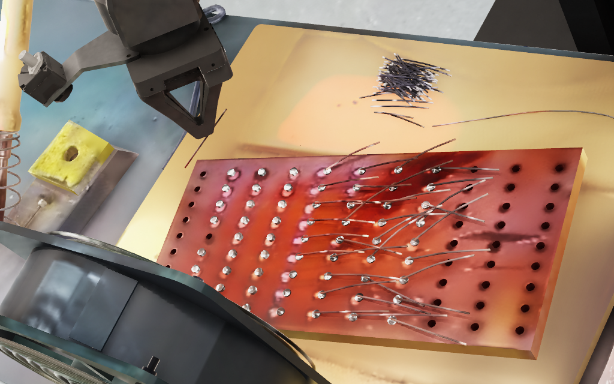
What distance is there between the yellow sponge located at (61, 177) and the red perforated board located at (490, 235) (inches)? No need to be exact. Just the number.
18
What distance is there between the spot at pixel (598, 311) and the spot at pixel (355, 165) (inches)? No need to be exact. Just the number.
8
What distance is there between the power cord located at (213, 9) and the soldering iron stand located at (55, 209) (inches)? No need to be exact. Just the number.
10
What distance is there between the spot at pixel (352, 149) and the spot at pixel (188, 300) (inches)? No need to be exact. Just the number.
11
